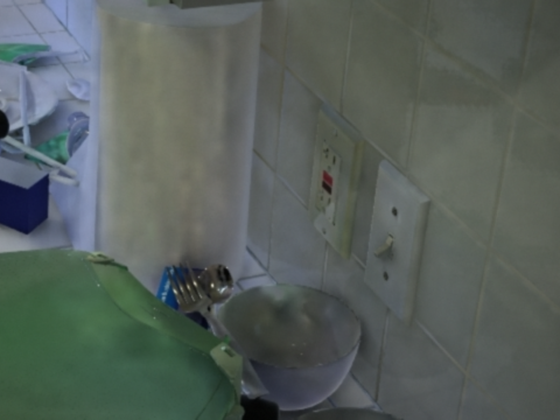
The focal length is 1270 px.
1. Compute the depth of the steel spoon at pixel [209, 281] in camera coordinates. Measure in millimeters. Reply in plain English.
The distance from the camera to the steel spoon at pixel [209, 281] is 1129 mm.
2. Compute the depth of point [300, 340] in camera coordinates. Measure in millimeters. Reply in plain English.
The distance from the camera to point [300, 340] is 1141 mm.
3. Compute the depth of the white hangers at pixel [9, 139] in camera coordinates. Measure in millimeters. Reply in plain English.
The distance from the camera to the white hangers at pixel [9, 139] is 1396 mm.
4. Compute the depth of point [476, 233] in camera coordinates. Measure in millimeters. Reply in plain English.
The distance from the camera to point [476, 233] is 907 mm.
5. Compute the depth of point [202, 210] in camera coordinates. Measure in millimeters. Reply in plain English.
The distance from the camera to point [202, 210] is 1153 mm.
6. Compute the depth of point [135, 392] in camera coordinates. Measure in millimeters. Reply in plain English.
The distance from the camera to point [135, 392] is 701 mm.
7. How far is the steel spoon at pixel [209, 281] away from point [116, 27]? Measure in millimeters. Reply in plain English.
In the real scene, the steel spoon at pixel [209, 281] and point [116, 27] are separated by 238 mm, point to point.
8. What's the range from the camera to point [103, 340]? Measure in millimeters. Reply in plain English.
Point [103, 340] has a depth from the camera of 746 mm.
